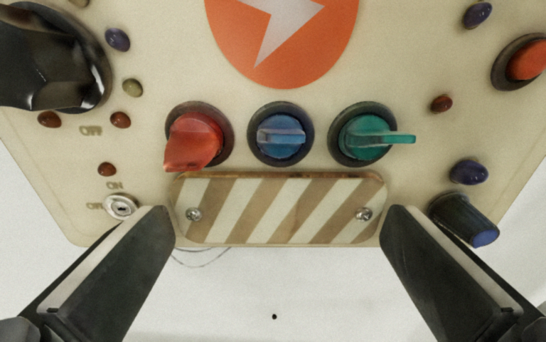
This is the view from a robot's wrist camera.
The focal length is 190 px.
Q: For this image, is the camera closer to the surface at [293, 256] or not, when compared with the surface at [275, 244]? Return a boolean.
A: False
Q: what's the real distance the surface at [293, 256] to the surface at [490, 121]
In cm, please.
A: 12.4
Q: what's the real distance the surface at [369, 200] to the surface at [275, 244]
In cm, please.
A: 4.6
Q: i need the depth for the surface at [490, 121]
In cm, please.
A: 6.4
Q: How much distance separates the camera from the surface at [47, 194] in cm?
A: 7.6
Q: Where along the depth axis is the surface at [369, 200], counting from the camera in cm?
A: 7.2
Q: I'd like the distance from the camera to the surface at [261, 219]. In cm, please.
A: 7.6
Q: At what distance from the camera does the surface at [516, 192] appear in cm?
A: 7.6
